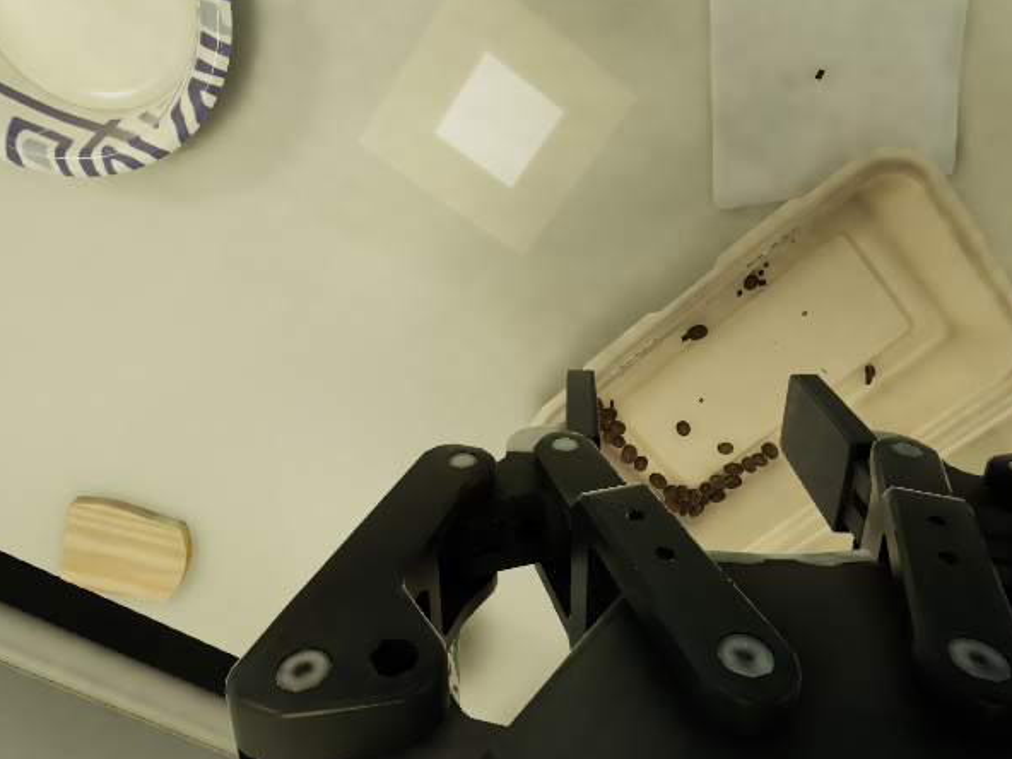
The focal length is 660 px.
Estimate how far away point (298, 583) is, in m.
0.423
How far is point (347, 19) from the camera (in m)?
0.310
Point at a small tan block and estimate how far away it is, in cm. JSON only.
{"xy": [118, 561], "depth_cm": 40.0}
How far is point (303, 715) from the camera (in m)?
0.069
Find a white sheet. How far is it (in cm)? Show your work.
Position in the image: (799, 2)
Edges: (711, 62), (960, 57)
Span in the image = √((960 - 711)² + (62 - 57)²) = 249 px
True span ≈ 12.4 cm
Depth = focal length · true span / span in the image = 660 · 12.4 / 249 = 32.9 cm
